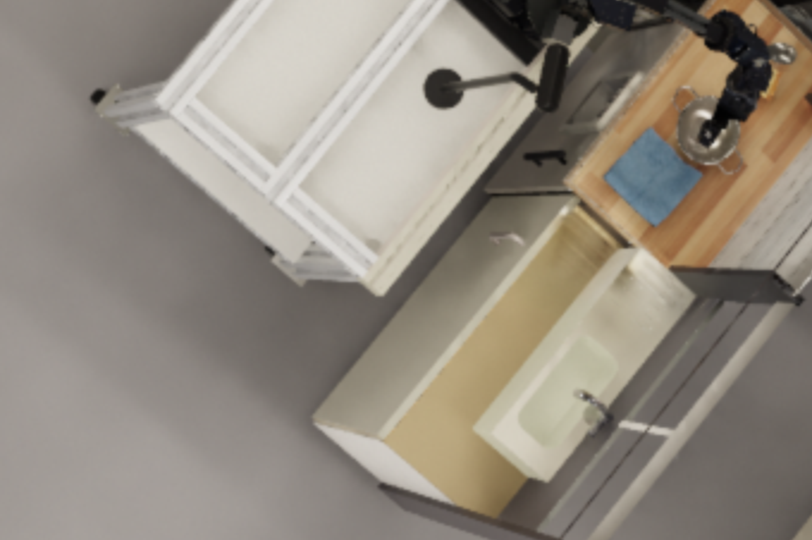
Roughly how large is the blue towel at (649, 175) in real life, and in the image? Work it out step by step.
Physical size ≈ 10.8 cm
Edge pixels: (625, 153), (680, 203)
Size in the image = √((680 - 625)² + (203 - 153)²) = 74 px
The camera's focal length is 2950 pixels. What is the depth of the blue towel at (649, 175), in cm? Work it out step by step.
Depth = focal length · physical size / size in the image = 2950 · 10.8 / 74 = 430.5 cm
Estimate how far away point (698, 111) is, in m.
4.22
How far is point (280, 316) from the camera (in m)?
4.59
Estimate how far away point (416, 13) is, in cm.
412.6
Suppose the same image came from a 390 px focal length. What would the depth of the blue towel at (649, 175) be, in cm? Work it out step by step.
Depth = focal length · physical size / size in the image = 390 · 10.8 / 74 = 56.9 cm
